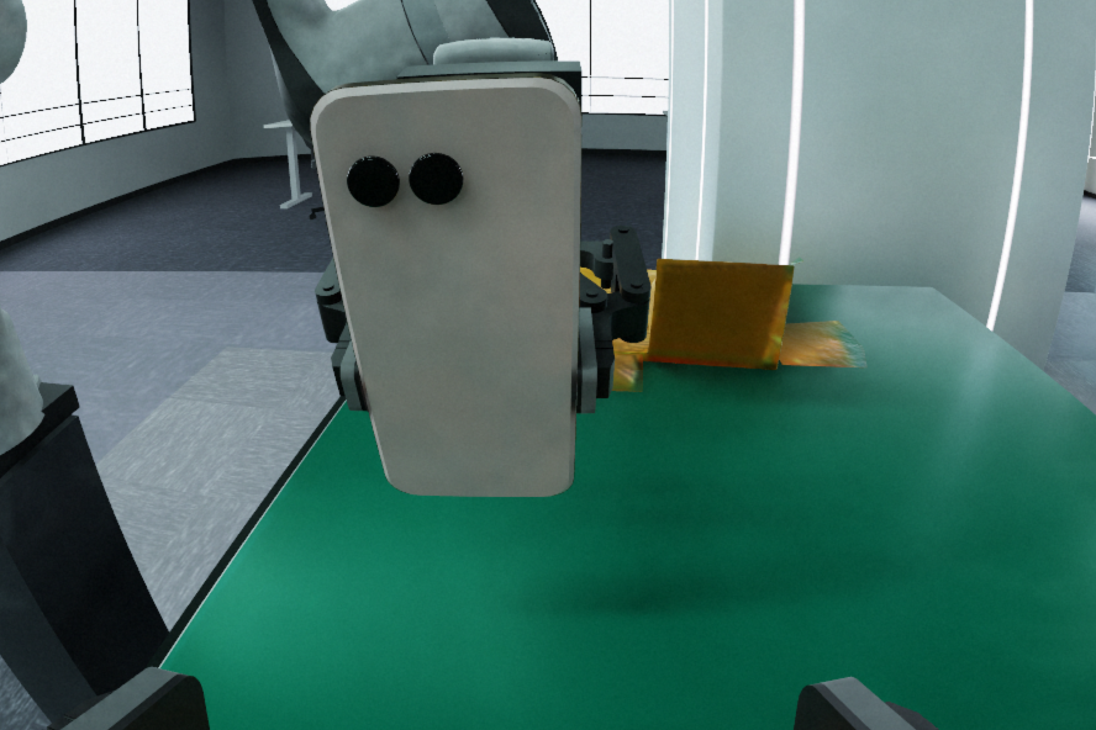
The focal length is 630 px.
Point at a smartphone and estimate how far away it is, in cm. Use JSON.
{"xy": [464, 369], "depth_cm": 20.7}
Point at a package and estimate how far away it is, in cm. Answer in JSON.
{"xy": [726, 332], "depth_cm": 60.7}
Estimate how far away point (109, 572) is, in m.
0.485
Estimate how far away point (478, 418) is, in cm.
22.0
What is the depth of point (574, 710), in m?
0.267
